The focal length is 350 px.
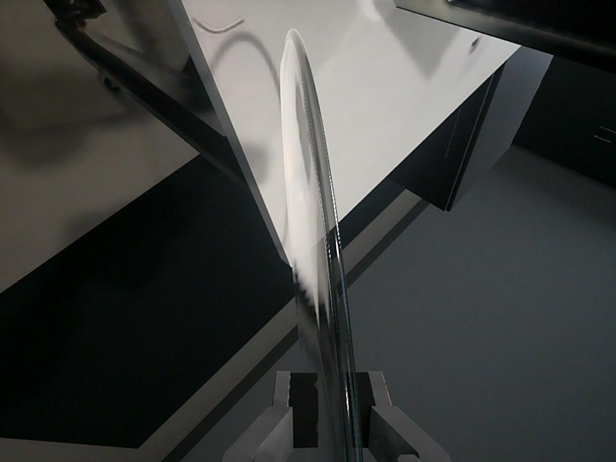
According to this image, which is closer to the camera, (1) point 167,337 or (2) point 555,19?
(2) point 555,19

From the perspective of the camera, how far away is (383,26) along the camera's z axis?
1.319 feet

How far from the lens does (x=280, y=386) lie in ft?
0.38

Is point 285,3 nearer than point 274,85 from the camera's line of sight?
Yes

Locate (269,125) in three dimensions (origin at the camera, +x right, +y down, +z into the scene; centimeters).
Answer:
(-3.9, -10.7, 36.0)

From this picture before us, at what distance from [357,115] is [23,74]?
80.5 centimetres

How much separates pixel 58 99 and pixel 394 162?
2.721 feet

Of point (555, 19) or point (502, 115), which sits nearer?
point (555, 19)

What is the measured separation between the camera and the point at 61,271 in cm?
113.3

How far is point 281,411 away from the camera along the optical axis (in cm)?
10.7

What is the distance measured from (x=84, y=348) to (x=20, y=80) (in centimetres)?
102.4

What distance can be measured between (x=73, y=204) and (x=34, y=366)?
2.183 ft

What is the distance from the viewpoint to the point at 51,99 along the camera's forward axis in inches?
33.97

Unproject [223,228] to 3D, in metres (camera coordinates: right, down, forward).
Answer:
(-0.381, -0.009, 1.599)

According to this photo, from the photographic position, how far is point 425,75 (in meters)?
0.54

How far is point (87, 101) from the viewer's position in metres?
0.92

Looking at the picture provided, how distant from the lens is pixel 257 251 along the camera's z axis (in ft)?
6.28
